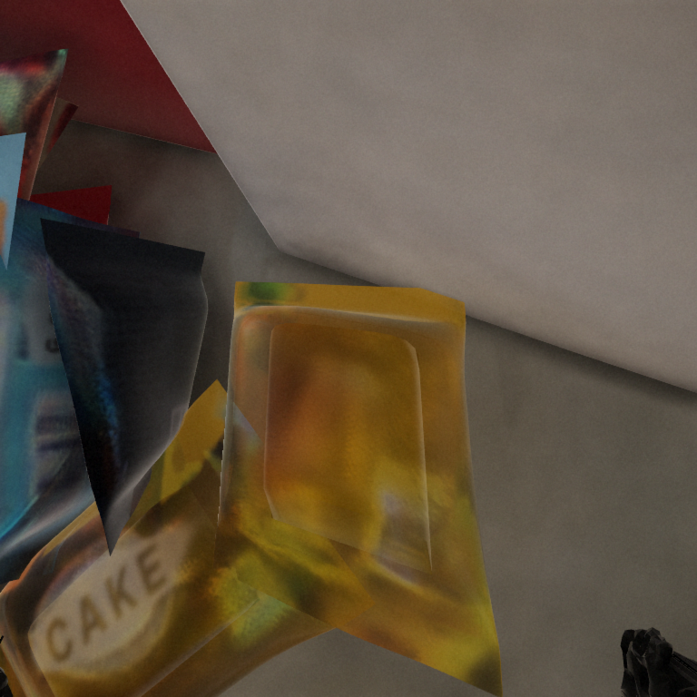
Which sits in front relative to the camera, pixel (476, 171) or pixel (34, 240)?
pixel (476, 171)
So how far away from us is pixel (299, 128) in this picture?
approximately 16.1cm
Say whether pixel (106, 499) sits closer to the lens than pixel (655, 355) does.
yes
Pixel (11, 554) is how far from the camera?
approximately 20.0cm
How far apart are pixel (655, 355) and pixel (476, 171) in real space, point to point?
approximately 8.4cm
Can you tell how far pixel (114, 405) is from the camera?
approximately 17.0cm
